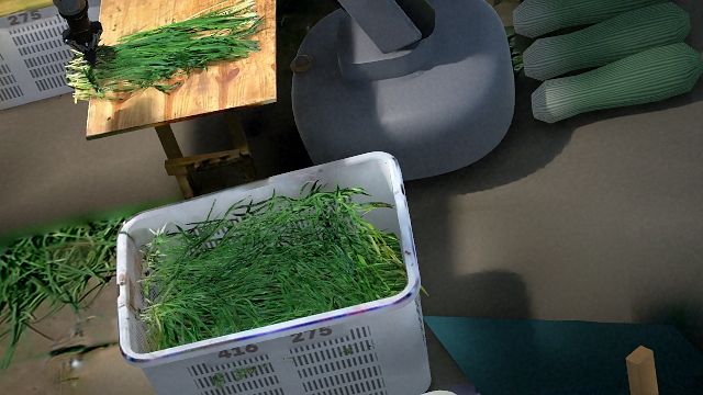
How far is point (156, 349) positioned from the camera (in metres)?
4.441

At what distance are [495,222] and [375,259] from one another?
39.6 cm

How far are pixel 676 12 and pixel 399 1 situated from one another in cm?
78.1

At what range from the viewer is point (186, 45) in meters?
4.643

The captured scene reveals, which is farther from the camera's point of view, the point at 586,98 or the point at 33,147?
the point at 33,147

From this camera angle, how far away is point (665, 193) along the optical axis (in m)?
4.785

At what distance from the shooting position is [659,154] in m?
4.886

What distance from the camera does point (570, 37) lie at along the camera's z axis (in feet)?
16.860

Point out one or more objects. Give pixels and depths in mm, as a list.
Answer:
- chives [288, 281]: 4471 mm
- green ribbed bundles [669, 70]: 4950 mm

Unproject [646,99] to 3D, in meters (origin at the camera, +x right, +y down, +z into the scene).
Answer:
(0.750, -0.250, 4.968)

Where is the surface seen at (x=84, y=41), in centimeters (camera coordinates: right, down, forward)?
(-60.6, -35.4, 442.3)

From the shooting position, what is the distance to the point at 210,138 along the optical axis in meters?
5.354

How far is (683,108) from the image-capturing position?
4983mm

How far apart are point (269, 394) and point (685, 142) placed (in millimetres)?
1264

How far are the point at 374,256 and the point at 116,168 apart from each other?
45.38 inches

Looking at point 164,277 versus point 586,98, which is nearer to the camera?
point 164,277

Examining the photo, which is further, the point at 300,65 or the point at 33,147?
the point at 33,147

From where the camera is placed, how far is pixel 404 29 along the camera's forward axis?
15.821ft
